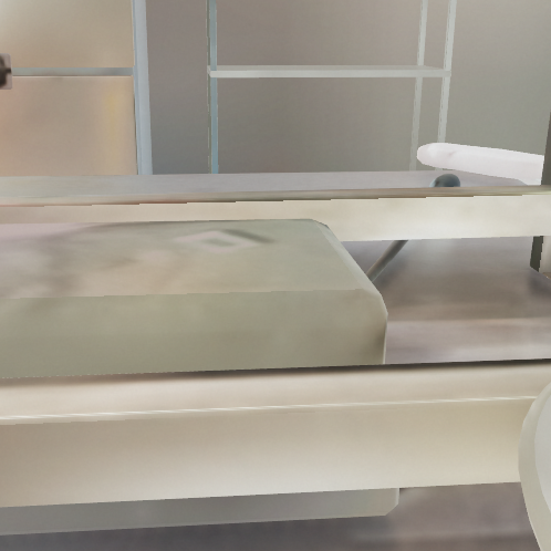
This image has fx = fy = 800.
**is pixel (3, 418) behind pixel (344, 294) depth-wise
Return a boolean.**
false

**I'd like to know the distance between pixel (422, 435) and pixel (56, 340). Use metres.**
about 0.097 m

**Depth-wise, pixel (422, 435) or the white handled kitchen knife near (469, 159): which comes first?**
pixel (422, 435)

